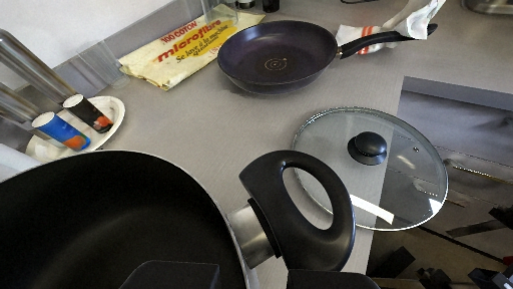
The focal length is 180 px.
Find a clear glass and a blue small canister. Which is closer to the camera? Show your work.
Clear glass: pixel (98, 59), depth: about 48.8 cm
Blue small canister: pixel (69, 137), depth: about 40.1 cm
Compare the depths: 40.1 < 48.8
Closer to the camera: blue small canister
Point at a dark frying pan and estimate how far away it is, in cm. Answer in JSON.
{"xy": [288, 60], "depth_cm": 52.8}
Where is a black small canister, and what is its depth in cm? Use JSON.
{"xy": [87, 116], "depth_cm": 41.2}
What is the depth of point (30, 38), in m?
0.434
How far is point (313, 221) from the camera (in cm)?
28.5
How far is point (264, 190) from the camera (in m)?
0.117
